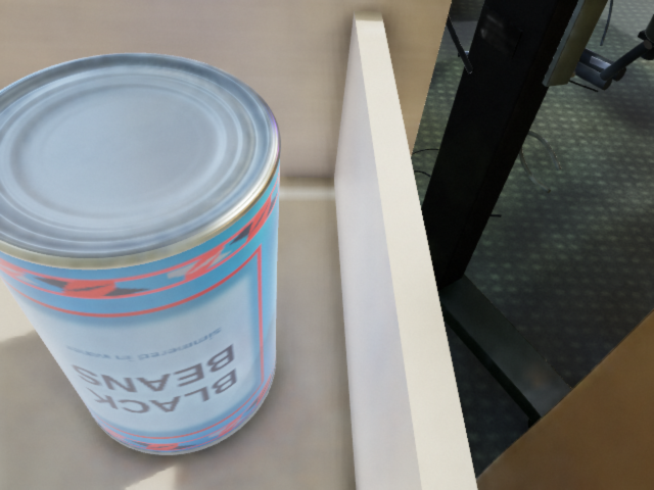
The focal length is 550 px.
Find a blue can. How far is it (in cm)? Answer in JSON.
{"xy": [183, 368], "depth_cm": 14.8}
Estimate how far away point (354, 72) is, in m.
0.216
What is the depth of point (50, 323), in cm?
12.9
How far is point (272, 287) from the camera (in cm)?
16.5
